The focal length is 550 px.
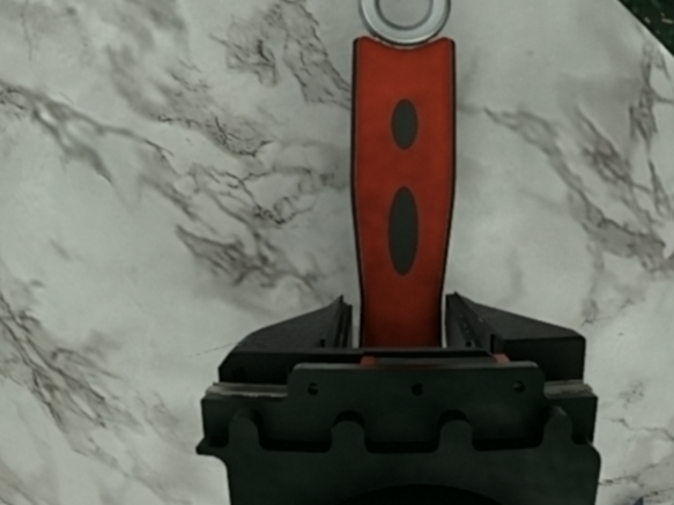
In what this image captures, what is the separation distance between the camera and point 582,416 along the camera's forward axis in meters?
0.100

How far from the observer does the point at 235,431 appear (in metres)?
0.100

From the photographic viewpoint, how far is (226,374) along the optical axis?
4.58 inches

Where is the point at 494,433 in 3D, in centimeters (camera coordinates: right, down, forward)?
(3.1, 3.6, 10.2)

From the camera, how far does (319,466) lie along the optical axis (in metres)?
0.099

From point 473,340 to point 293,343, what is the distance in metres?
0.051

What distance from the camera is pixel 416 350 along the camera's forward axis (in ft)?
0.378

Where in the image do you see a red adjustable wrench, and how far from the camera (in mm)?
(404, 191), 171 mm

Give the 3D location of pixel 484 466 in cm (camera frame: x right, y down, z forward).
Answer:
(2.8, 4.1, 9.7)

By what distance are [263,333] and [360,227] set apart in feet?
0.191

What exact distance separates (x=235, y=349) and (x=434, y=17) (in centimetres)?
11.4

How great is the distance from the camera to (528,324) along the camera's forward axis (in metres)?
0.133

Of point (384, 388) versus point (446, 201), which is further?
point (446, 201)

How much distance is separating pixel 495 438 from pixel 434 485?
0.051ft

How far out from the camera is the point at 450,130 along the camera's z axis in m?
0.166

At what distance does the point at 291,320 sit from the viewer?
14.8 centimetres
